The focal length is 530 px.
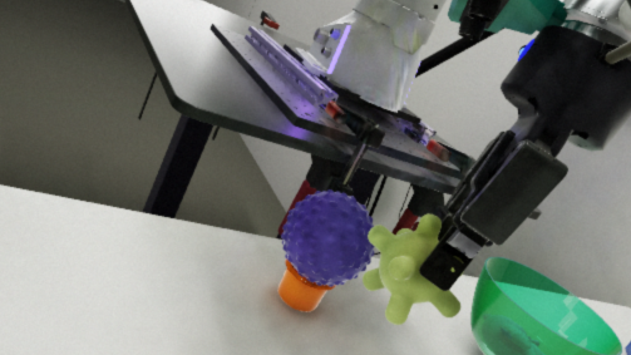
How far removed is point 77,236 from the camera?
43.6 centimetres

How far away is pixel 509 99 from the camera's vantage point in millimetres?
355

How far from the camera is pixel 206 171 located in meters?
2.228

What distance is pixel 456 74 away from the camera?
5.114ft

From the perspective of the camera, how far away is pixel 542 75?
1.025 ft

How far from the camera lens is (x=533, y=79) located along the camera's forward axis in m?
0.315

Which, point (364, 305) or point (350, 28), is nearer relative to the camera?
point (364, 305)

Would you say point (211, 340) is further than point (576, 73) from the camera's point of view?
Yes

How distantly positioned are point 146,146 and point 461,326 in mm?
1818

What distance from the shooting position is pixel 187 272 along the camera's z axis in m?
0.461

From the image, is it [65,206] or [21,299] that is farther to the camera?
[65,206]

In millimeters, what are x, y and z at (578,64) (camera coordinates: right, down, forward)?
(151, -65, 303)

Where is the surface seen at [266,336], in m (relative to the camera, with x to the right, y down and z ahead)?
(-0.040, 0.129, 0.433)

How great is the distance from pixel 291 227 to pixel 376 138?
0.590 ft

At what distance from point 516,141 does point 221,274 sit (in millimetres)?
284

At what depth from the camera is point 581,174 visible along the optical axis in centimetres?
116.1

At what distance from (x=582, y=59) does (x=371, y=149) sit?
39.5cm

